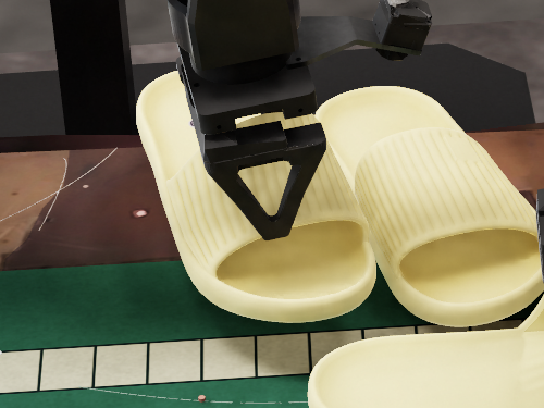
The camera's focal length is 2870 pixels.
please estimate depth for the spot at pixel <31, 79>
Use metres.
2.51 m.
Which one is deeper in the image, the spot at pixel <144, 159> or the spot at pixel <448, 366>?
The spot at pixel <144, 159>.
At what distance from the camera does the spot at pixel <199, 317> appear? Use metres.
1.67 m.
